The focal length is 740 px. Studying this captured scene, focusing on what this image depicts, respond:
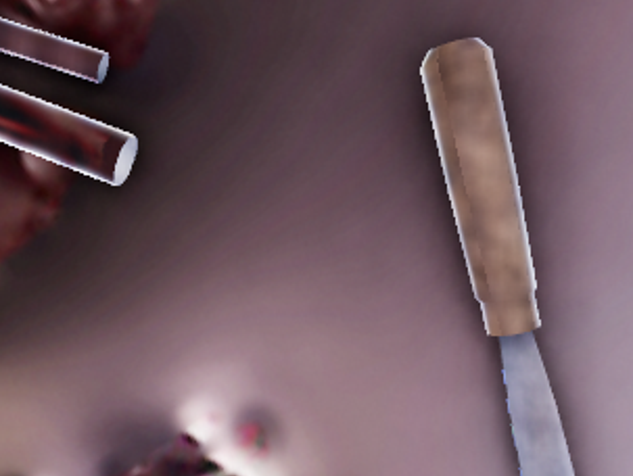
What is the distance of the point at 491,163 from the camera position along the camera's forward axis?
0.301m

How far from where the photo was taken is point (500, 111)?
1.000 ft

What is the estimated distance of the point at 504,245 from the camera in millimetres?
304

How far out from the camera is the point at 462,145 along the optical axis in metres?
0.302

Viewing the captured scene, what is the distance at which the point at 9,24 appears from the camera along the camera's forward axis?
32.2 cm

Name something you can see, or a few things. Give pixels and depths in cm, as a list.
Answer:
- wooden-handled blade (510, 264): 30.5 cm
- cut cane (1, 117): 31.6 cm

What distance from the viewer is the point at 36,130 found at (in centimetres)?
31.5

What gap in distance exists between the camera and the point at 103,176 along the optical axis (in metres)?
0.319
